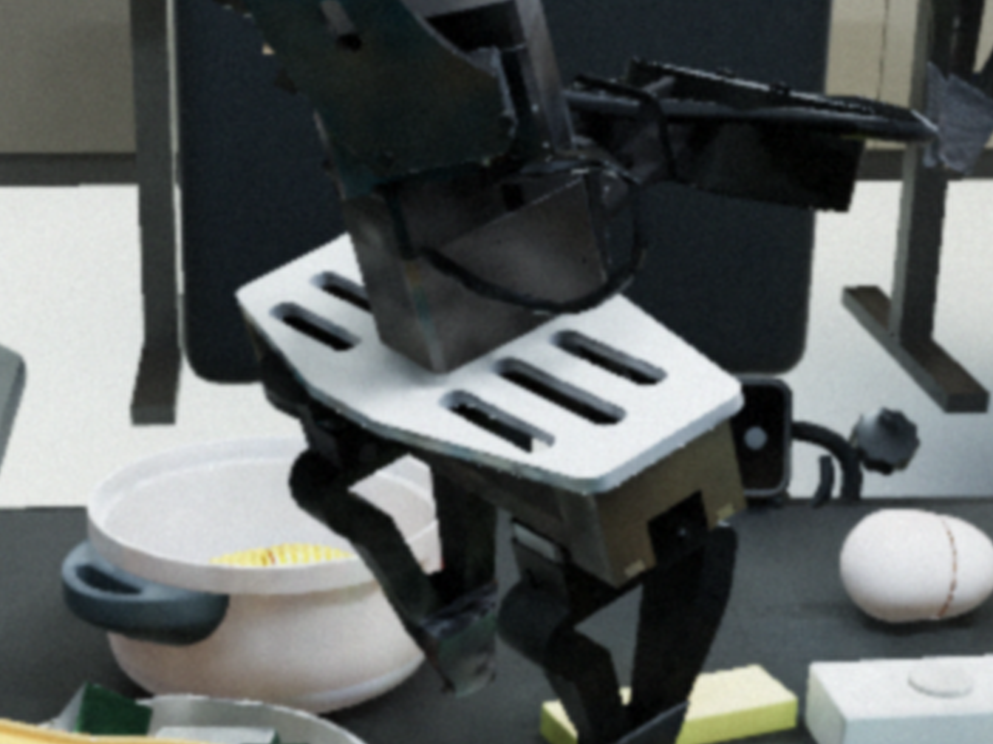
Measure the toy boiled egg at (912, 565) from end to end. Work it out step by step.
Physical span ~ 3.8 cm
Opposite edges: (840, 565), (956, 565)
Span in the image = 956 - 840 = 116 px
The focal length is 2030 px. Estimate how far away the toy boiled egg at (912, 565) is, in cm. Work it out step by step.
Depth = focal length * physical span / span in the image = 2030 * 3.8 / 116 = 66.5 cm
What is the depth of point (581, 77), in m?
0.467
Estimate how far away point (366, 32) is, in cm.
38.9
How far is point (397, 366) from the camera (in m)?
0.452
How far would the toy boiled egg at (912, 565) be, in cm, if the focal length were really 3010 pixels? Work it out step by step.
Depth = focal length * physical span / span in the image = 3010 * 3.8 / 116 = 98.6 cm
